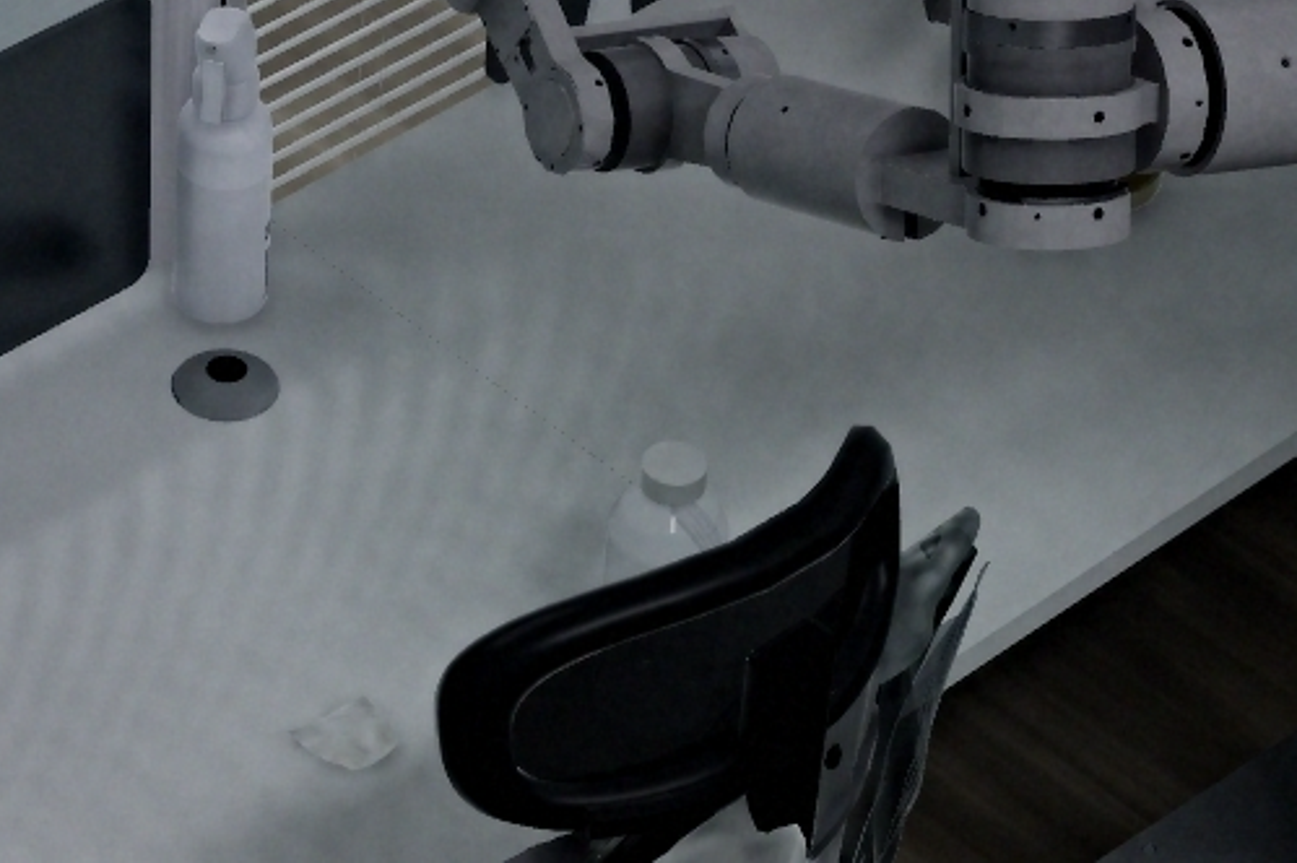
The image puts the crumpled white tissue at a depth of 11.1 ft.
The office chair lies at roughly 9.7 ft from the camera.
